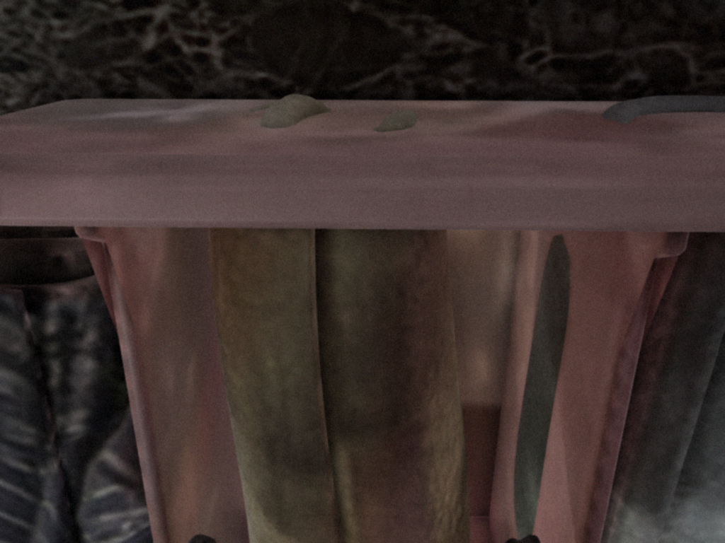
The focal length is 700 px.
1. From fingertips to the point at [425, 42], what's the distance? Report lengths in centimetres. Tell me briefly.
About 9.4 centimetres from the point at [425, 42].
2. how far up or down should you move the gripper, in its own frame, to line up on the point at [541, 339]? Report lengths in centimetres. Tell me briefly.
Approximately 0.9 centimetres up.
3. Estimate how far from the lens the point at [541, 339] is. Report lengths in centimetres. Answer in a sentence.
Its depth is about 12.2 centimetres.
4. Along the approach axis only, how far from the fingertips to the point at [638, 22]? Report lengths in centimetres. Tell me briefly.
Close to 7.8 centimetres.
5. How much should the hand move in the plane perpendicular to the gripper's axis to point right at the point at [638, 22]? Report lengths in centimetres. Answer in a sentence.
Translate 5.0 centimetres to the right and 5.5 centimetres up.
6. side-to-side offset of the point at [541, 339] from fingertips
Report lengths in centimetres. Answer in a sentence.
I'd say 3.1 centimetres to the right.
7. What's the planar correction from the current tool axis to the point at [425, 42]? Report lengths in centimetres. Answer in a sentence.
The in-plane displacement from the gripper axis to the point at [425, 42] amounts to 1.1 centimetres to the right and 5.1 centimetres up.
